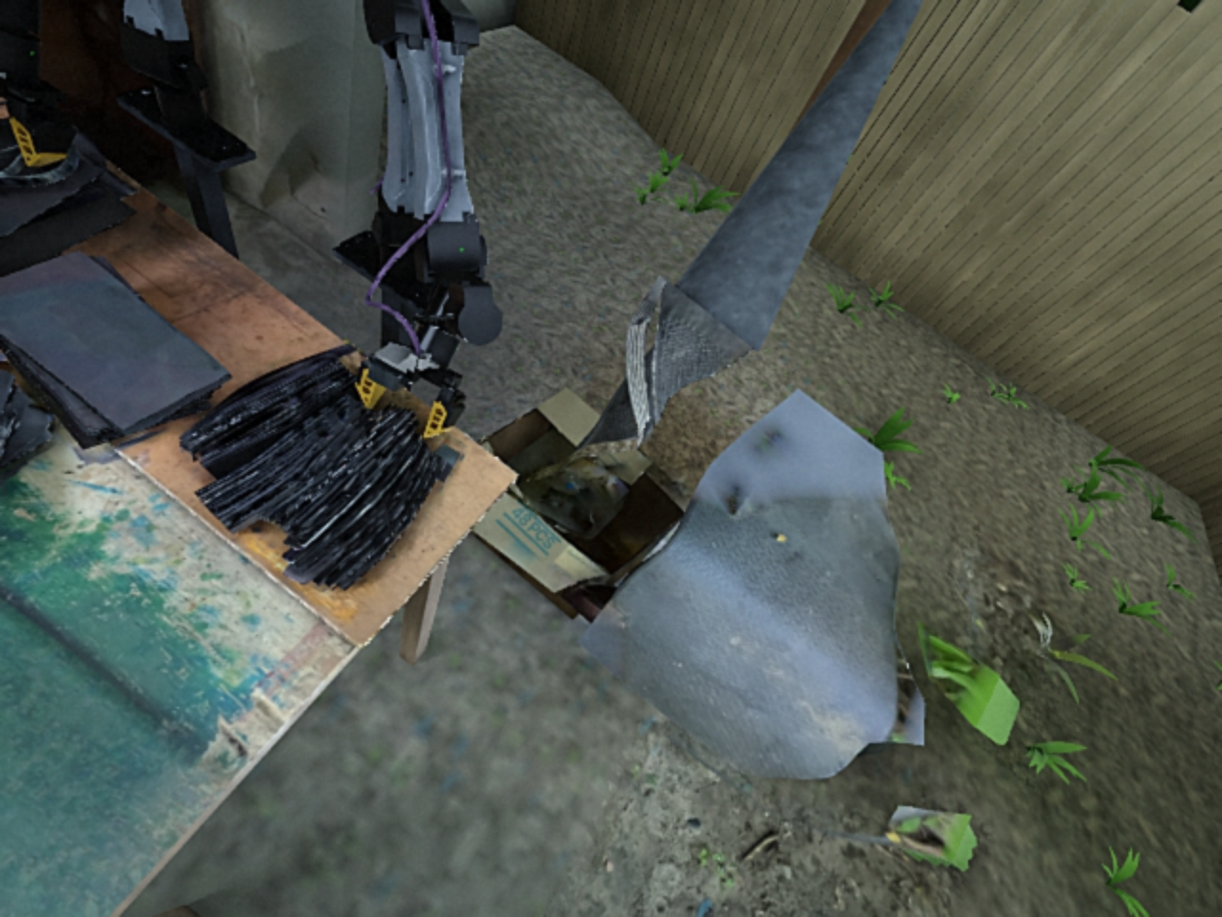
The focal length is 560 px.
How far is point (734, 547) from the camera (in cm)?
126.1
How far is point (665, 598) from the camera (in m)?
1.228
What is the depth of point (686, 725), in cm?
134.2
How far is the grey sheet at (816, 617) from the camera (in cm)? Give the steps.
Real size ~ 72.7 cm
Opposite edges: (683, 515), (923, 699)
Apparent size = sqrt((923 - 683)**2 + (699 - 515)**2) = 302 px
Distance from the camera = focal length * real size / apparent size = 560 * 72.7 / 302 = 134.8 cm
